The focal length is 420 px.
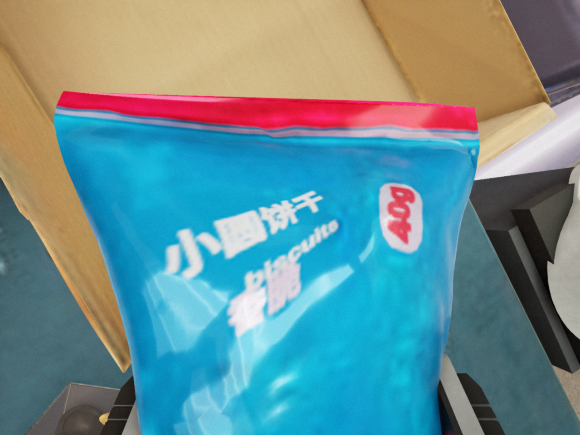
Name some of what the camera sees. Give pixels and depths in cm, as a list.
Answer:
- blue snack bag (355, 235): 9.7 cm

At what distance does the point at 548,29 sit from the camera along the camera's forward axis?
0.378 m

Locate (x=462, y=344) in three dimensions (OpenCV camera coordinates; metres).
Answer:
(0.142, 0.104, 0.343)

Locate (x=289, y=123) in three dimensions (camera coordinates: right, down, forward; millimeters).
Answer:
(0, -27, 120)

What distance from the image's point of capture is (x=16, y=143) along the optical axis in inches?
8.26

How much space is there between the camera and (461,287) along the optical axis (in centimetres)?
34.2

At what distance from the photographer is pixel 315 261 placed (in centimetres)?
9.4

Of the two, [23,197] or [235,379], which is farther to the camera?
[23,197]

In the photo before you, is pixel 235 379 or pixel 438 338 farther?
pixel 438 338

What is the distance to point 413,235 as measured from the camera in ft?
0.345

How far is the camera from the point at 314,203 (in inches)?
4.09

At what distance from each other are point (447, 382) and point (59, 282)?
0.874 feet

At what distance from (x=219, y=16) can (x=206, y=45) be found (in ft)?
0.077

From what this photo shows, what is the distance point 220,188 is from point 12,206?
244 mm

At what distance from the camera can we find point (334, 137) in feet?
0.403

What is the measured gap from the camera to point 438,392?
10.7cm

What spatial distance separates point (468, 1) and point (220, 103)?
19.6 centimetres

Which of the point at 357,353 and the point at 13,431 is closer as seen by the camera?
the point at 357,353
